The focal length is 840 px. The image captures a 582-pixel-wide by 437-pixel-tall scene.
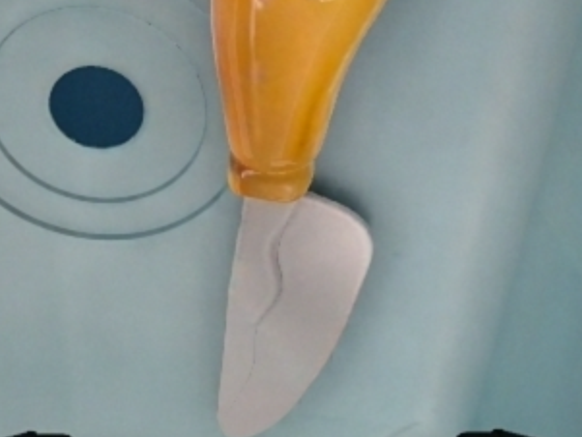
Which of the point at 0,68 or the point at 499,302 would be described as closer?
the point at 0,68

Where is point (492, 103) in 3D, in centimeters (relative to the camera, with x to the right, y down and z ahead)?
(3.6, -2.1, 15.5)

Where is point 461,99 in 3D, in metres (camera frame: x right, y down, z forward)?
(0.031, -0.022, 0.155)

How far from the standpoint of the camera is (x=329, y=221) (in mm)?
161

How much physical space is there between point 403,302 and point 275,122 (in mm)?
62

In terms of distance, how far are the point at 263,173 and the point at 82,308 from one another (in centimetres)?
6.0

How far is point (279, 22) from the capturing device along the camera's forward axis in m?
0.129

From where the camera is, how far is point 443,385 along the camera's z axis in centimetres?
19.8

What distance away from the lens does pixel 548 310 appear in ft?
0.501

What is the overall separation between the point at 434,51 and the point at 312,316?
2.37 inches

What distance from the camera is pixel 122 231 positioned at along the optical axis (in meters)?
0.172

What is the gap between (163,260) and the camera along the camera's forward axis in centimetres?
17.5

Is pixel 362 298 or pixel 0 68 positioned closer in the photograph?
pixel 0 68

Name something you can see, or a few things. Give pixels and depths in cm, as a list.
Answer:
- yellow handled white utensil (296, 58): 13.3 cm

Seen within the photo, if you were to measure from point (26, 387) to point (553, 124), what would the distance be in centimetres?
13.1

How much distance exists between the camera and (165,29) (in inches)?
5.73

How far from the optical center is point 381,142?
160 millimetres
